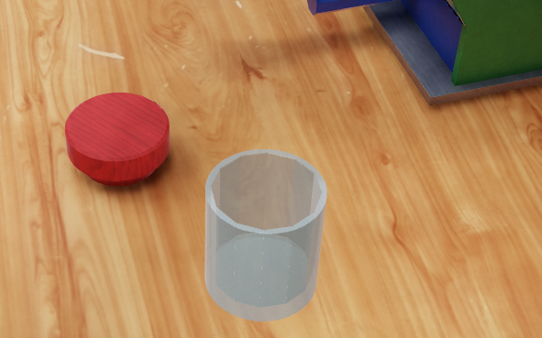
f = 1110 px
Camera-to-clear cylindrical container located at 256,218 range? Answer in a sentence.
The camera is separated from the clear cylindrical container located at 256,218 by 59.7 cm.

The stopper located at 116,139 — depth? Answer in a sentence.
From where the picture was taken, the stopper located at 116,139 is about 62.4 cm away.

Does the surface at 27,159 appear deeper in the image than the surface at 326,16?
No

